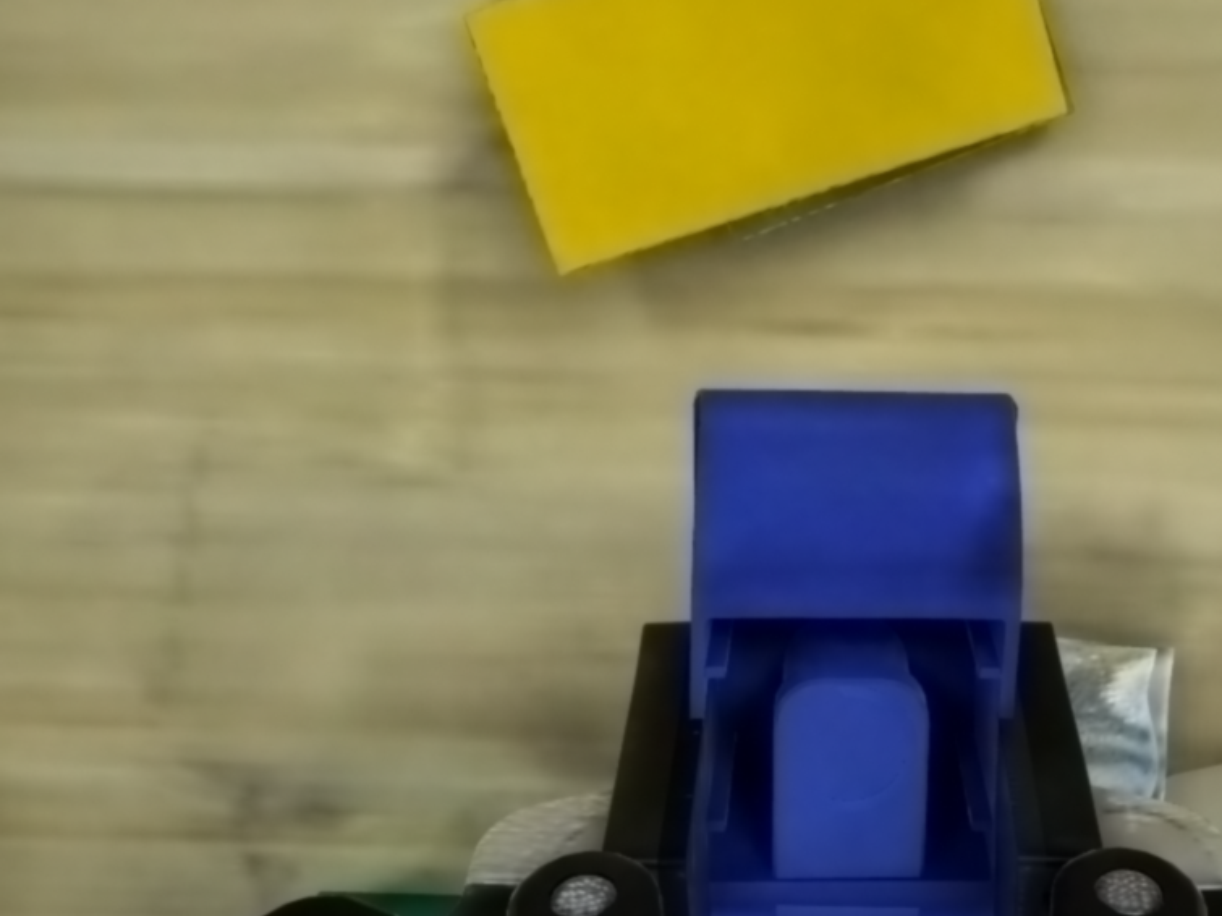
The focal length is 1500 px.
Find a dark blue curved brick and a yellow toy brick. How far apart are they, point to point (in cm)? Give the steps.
Dark blue curved brick: at (845, 664), depth ≈ 14.4 cm
Yellow toy brick: at (721, 62), depth ≈ 17.3 cm
Difference in the image plane ≈ 6.8 cm
Depth difference = 17.3 - 14.4 = 2.9 cm
Distance = √(difference in the image plane² + depth difference²) = √(6.8² + 2.9²) = 7.4 cm
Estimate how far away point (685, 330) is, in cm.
21.2
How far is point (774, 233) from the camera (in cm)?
20.7
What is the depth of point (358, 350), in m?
0.213
